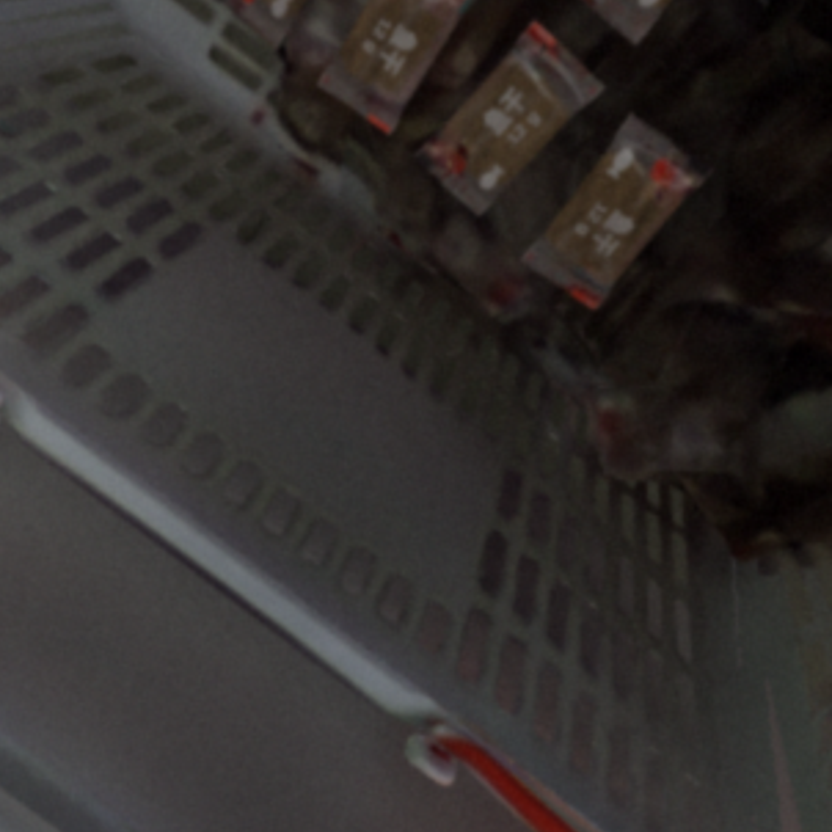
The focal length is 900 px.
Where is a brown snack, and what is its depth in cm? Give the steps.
Position in the image: (582, 230)
Opposite edges: (562, 286), (672, 141)
Apparent size = √((672 - 562)² + (286 - 141)²) = 182 px
True size ≈ 7.2 cm
Distance from the camera = focal length × true size / apparent size = 900 × 7.2 / 182 = 35.6 cm
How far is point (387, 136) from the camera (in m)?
0.407
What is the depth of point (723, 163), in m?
0.346
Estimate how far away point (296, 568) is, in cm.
28.2
